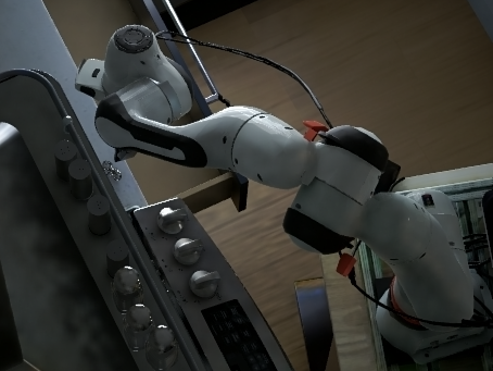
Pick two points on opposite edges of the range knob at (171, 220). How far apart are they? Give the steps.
Real size: about 5.3 cm
Endpoints: (157, 220), (184, 220)
Apparent size = 184 - 157 = 27 px
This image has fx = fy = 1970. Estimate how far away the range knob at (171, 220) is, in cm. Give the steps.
Distance = focal length * real size / apparent size = 1970 * 5.3 / 27 = 386.7 cm
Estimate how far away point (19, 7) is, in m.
3.87
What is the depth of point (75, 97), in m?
3.80
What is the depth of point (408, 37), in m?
4.83
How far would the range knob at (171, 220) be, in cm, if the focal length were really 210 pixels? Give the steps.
Distance = focal length * real size / apparent size = 210 * 5.3 / 27 = 41.2 cm
